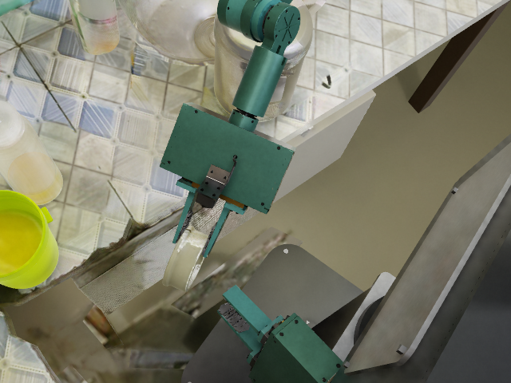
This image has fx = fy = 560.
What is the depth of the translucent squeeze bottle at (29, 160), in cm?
76.5
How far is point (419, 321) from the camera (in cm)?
39.8
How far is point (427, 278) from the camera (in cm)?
46.1
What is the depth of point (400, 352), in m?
0.38
